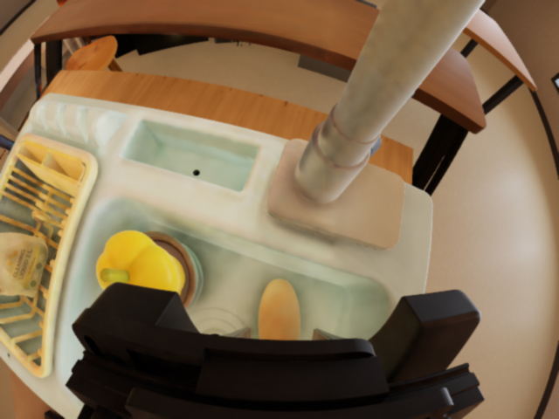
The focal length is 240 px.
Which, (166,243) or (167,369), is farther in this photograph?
(166,243)

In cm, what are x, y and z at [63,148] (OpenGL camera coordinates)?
(-16.5, 4.6, -12.8)

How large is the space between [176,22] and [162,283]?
227mm

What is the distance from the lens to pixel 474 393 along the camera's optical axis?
0.082 feet

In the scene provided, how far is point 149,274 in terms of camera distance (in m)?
0.10

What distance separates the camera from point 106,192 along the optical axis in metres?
0.13

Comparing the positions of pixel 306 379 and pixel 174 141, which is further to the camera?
pixel 174 141

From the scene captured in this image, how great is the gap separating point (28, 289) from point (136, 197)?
16.4cm

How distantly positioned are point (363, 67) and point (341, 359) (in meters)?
0.07

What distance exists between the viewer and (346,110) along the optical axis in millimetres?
73

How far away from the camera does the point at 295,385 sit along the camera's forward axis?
29 millimetres

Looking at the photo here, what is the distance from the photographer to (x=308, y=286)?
0.19 metres

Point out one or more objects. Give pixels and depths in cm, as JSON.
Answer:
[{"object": "faucet", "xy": [422, 28], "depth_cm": 3.4}, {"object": "orange-brown potato", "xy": [274, 326], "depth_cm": 15.0}, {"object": "yellow dish rack", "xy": [55, 162], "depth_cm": 13.9}]

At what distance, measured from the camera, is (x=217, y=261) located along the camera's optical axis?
0.608 ft

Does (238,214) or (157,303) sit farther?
(238,214)

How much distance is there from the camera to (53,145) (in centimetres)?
12.7

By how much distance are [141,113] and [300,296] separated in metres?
0.19

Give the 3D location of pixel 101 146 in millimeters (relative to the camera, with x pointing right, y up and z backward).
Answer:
(-130, 46, -138)
